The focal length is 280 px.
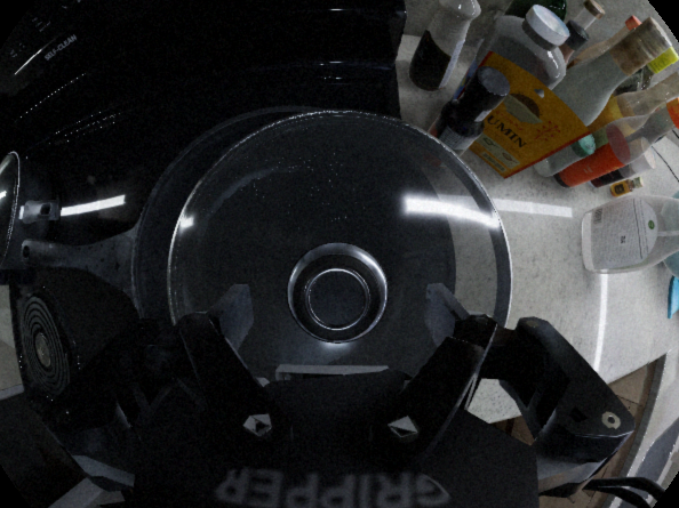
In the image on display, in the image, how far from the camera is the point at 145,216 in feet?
0.649

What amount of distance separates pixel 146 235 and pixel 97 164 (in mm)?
234

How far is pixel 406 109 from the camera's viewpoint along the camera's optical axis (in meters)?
0.335

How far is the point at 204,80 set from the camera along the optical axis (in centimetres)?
27.9

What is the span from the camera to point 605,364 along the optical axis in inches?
12.06

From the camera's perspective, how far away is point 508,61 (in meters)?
0.167

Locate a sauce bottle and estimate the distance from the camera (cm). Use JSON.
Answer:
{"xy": [625, 142], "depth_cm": 17.5}

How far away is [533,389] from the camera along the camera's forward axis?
0.070 metres

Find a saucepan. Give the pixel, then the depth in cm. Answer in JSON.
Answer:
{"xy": [38, 190], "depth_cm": 22.9}

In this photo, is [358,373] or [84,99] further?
[84,99]

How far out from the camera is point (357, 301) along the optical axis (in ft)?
0.448

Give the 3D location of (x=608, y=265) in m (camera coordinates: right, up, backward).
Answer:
(0.391, -0.015, -0.263)

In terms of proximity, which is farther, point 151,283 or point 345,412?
point 151,283

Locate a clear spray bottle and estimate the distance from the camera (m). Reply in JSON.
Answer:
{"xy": [652, 238], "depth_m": 0.185}

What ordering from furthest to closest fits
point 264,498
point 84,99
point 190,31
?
point 84,99 → point 190,31 → point 264,498

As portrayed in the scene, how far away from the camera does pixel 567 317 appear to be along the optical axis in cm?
31.4

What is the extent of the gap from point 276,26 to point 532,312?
47.2cm

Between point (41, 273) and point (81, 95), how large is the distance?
302 mm

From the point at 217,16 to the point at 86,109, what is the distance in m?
0.280

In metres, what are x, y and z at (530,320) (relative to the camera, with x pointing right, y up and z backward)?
(0.067, -0.023, -0.078)
